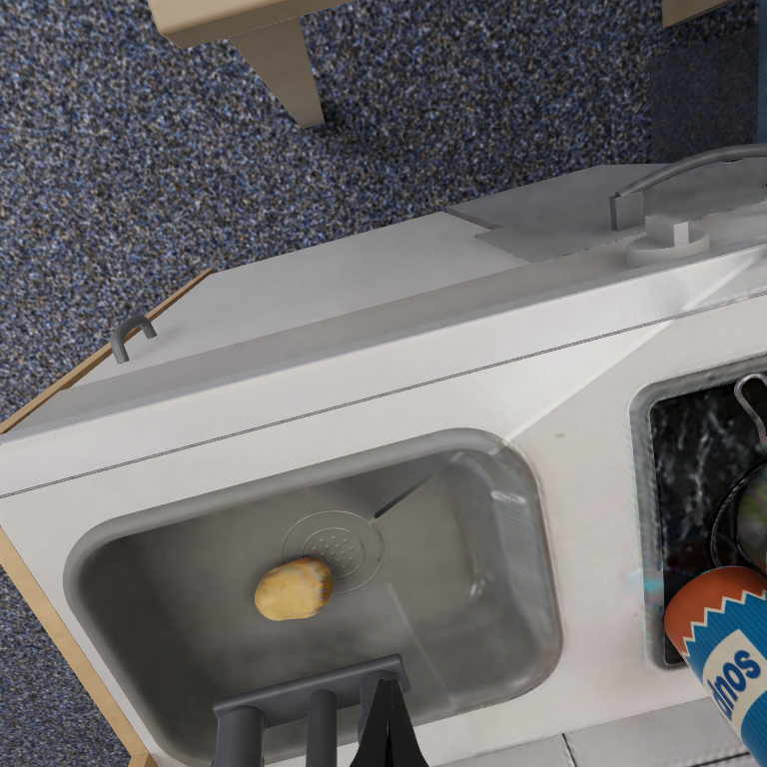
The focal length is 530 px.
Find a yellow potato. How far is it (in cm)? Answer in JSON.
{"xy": [278, 595], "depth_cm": 31.6}
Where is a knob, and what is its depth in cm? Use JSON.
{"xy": [662, 237], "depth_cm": 25.3}
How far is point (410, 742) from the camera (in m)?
0.13
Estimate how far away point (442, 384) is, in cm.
24.5
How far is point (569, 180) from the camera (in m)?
0.65
